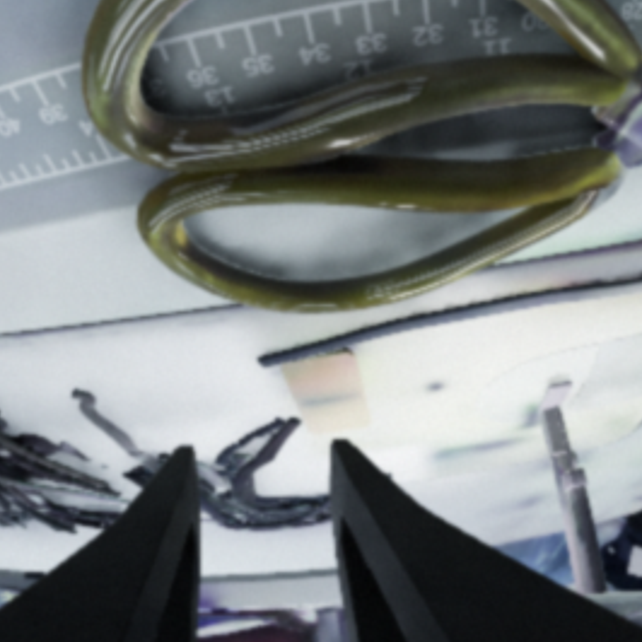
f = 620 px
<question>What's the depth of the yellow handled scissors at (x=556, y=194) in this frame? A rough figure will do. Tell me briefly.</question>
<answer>About 12 cm.</answer>
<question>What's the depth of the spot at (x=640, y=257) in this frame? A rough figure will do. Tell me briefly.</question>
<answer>About 16 cm.</answer>
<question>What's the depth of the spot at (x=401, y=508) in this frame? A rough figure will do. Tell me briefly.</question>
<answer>About 8 cm.</answer>
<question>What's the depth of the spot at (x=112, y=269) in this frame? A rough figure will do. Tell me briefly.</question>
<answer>About 15 cm.</answer>
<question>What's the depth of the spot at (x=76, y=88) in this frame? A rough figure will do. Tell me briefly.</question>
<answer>About 10 cm.</answer>
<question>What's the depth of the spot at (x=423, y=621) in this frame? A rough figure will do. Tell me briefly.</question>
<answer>About 6 cm.</answer>
